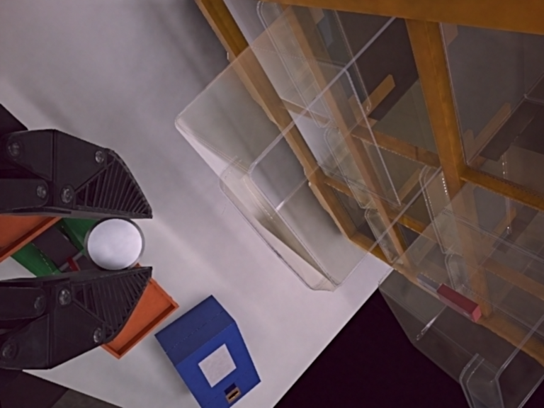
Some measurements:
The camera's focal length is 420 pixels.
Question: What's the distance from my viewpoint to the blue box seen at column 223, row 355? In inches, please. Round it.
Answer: 18

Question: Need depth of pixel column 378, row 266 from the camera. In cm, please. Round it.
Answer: 70

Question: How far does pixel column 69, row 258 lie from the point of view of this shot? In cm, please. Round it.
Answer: 32

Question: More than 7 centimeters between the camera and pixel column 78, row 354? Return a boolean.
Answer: True

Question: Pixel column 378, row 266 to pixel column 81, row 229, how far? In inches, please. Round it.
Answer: 19

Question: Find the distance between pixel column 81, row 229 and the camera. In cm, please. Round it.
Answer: 35

